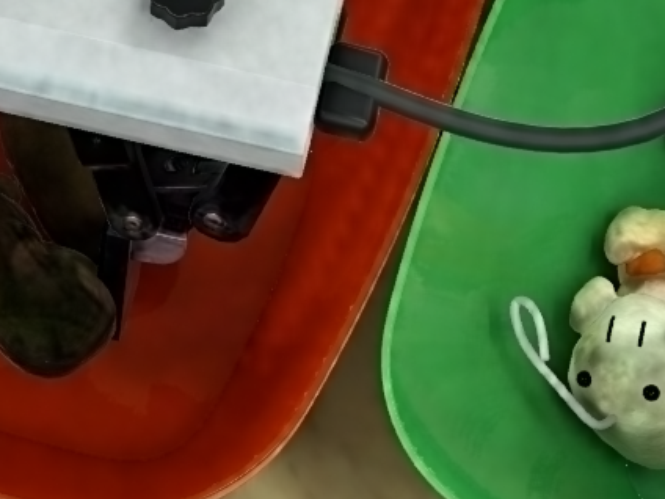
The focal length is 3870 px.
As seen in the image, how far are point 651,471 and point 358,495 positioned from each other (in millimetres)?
70

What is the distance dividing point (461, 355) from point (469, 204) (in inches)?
1.35

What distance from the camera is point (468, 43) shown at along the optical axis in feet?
2.867

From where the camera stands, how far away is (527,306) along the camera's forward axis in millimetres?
864

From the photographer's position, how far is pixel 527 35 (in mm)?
891

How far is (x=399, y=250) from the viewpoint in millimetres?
948

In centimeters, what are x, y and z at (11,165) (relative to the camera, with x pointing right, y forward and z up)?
(-7.8, 94.3, 2.0)

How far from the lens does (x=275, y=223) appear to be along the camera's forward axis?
37.38 inches

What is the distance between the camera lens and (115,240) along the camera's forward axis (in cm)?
87.4

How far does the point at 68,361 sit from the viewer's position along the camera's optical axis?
0.886 m

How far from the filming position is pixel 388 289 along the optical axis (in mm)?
943

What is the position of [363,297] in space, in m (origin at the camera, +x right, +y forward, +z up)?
(0.007, 0.847, -0.010)

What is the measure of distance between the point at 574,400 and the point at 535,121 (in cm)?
7.1

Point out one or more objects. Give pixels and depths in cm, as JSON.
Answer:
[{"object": "plush animal", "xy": [631, 371], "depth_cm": 86.9}]

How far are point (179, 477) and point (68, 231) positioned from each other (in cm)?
7.0
